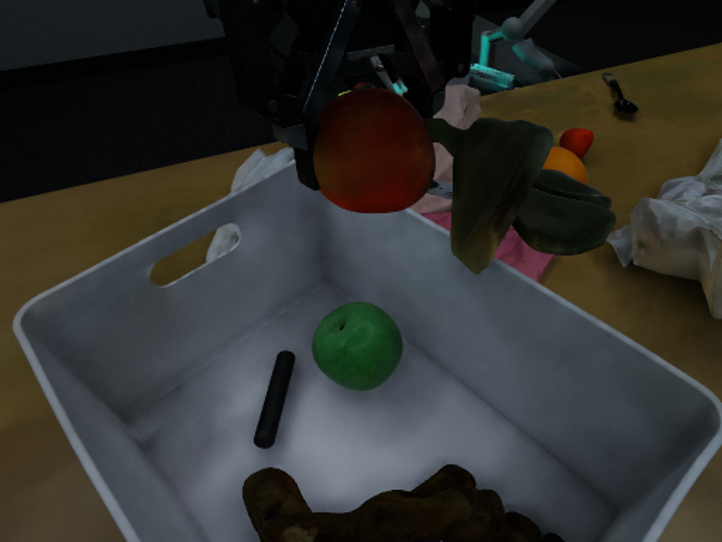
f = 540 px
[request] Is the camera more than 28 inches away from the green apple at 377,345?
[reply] No.
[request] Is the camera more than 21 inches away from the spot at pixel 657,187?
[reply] Yes.
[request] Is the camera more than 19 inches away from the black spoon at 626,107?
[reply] Yes.
